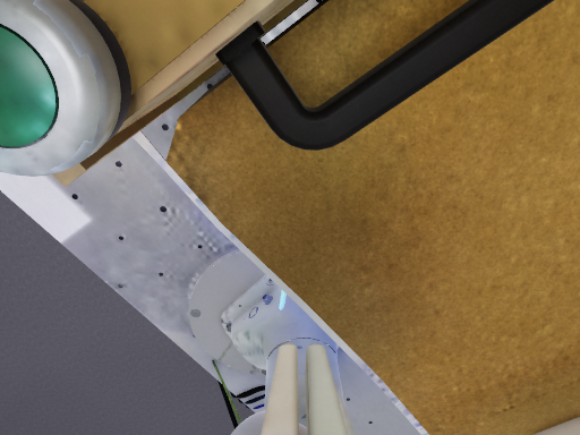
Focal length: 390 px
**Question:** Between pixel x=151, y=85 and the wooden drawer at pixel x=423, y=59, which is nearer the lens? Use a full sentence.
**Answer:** In the comparison between the wooden drawer at pixel x=423, y=59 and pixel x=151, y=85, the closer to the camera is pixel x=151, y=85.

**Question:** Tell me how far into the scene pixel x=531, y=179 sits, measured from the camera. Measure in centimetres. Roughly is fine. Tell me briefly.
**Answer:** The distance between the lens and pixel x=531, y=179 is 43 centimetres.

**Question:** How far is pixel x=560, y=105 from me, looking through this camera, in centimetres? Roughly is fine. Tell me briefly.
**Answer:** In camera coordinates, pixel x=560, y=105 has a depth of 39 centimetres.

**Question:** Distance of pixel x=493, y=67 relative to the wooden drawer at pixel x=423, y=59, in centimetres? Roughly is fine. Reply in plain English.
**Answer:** Straight-line distance, the wooden drawer at pixel x=423, y=59 to pixel x=493, y=67: 20 centimetres.

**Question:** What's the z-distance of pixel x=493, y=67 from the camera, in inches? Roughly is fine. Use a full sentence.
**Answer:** Relative to the camera, pixel x=493, y=67 sits at a depth of 15 inches.

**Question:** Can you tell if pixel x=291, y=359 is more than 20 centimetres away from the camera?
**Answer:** no

